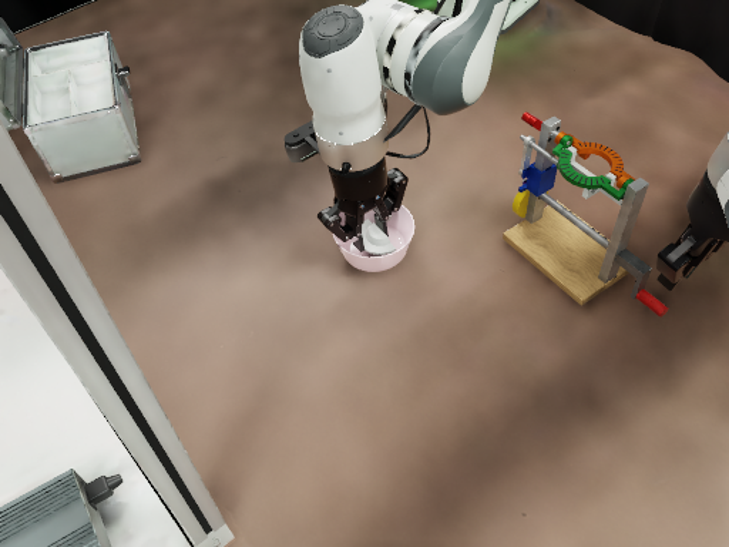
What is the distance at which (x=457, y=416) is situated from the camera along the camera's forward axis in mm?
842

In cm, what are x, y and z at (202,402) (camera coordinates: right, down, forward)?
(-20.9, 16.6, 87.7)

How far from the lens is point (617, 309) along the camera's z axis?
3.047 feet

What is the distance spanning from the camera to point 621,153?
3.685 ft

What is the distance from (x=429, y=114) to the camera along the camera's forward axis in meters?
1.22

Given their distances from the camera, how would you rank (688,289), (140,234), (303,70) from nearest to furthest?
(303,70) < (688,289) < (140,234)

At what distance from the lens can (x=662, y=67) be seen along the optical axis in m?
1.27

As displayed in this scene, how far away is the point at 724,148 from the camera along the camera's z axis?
0.65m

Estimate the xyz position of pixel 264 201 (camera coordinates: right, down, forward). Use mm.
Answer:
(-164, -117, 1107)

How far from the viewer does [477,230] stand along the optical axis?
1.04m

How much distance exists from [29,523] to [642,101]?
113.4cm

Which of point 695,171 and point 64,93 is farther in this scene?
point 64,93

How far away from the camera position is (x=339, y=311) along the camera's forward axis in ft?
3.14

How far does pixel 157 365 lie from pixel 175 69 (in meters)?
0.70

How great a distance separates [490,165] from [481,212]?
110 mm

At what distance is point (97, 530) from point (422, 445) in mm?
377

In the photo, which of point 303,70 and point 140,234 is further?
point 140,234
